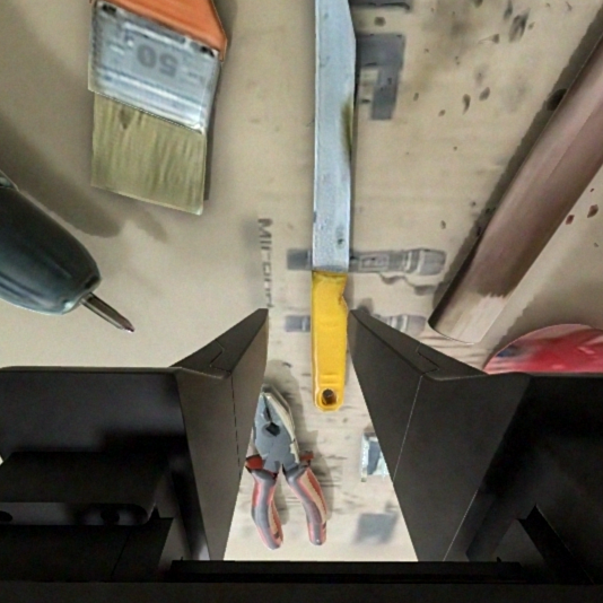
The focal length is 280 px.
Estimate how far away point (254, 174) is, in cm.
14.7
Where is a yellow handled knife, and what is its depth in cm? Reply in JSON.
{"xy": [339, 47], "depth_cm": 11.9}
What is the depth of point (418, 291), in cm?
17.7
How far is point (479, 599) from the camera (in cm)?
2.6
